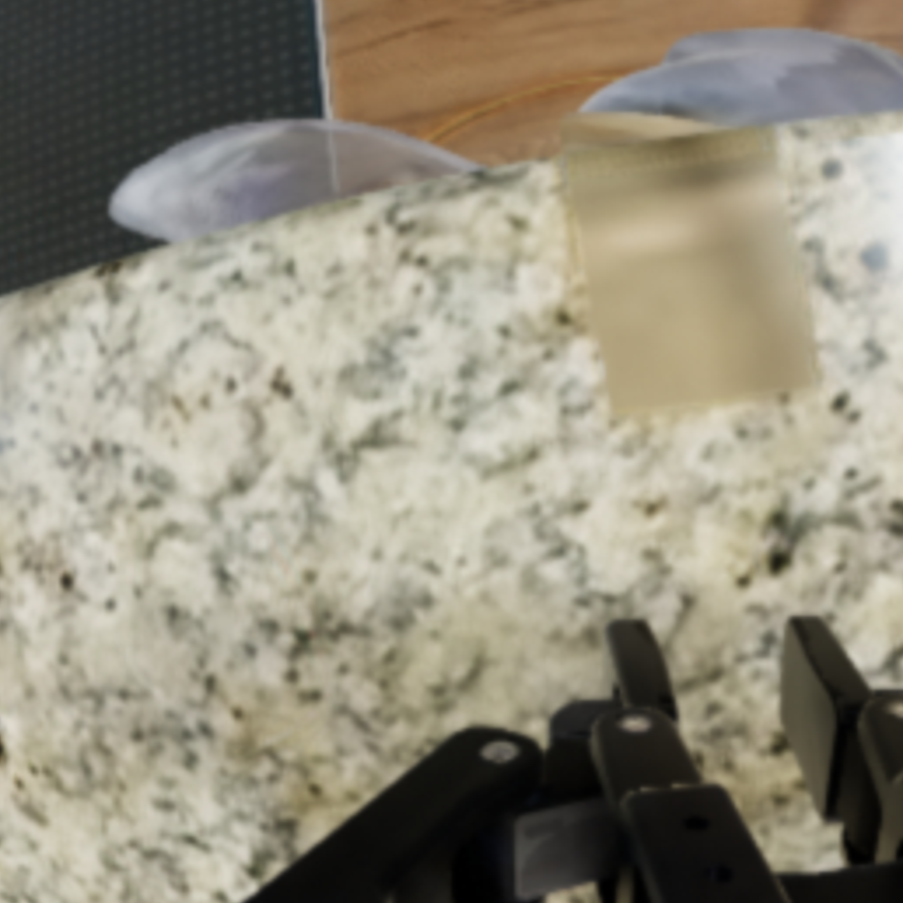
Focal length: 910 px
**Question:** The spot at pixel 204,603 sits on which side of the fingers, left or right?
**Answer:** Aligning the TCP with the spot at pixel 204,603 requires a shift to the left.

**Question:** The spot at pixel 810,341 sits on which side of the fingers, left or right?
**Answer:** Aligning the TCP with the spot at pixel 810,341 requires a shift to the right.

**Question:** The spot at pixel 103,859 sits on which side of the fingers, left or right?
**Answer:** Aligning the TCP with the spot at pixel 103,859 requires a shift to the left.

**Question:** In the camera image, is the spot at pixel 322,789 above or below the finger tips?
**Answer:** In the camera image, the spot at pixel 322,789 is below the finger tips.

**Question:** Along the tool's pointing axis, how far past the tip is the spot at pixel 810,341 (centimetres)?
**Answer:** The forward offset of the spot at pixel 810,341 from the gripper's fingertips along the tool axis is 4cm.

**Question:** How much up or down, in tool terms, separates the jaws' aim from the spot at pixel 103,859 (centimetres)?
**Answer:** The gripper's vertical error to the spot at pixel 103,859, expressed in its own frame, is 9cm down.

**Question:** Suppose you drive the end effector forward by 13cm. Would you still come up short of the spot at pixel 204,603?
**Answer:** No.

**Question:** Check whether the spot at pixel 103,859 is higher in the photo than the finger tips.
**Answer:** No.

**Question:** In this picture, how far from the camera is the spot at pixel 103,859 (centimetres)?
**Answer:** The z-distance from the camera to the spot at pixel 103,859 is 23cm.

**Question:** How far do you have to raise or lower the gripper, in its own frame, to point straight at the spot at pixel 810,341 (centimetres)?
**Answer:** The up/down offset of the spot at pixel 810,341 from the tool axis, in the gripper's own frame, is 6cm up.

